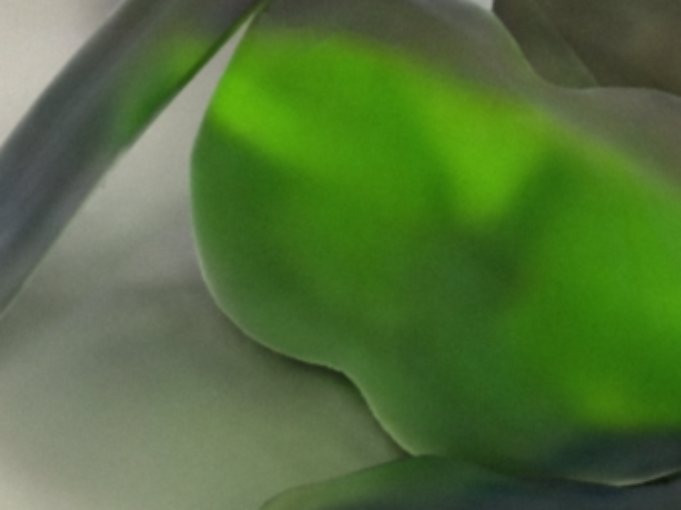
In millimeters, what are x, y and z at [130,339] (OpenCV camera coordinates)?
(-28, 11, 456)

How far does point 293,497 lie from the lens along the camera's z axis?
0.407 m

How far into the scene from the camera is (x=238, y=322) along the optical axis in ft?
1.459

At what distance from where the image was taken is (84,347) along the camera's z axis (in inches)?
17.84

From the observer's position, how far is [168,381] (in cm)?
45.1

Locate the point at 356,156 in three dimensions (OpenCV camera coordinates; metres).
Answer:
(0.002, -0.012, 0.423)

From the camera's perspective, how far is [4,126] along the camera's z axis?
0.486 m

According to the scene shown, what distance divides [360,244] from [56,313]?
5.2 centimetres

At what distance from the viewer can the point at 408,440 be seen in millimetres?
433

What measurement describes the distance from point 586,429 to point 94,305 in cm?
7.6

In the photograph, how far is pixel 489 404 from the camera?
0.420m

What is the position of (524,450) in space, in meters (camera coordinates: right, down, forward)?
(0.023, 0.024, 0.423)

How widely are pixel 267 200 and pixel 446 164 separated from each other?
2.5 cm

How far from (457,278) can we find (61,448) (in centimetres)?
5.8

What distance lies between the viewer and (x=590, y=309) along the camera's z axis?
41.6 cm

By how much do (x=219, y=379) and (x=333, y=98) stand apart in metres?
0.049

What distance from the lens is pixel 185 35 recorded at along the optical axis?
16.89 inches
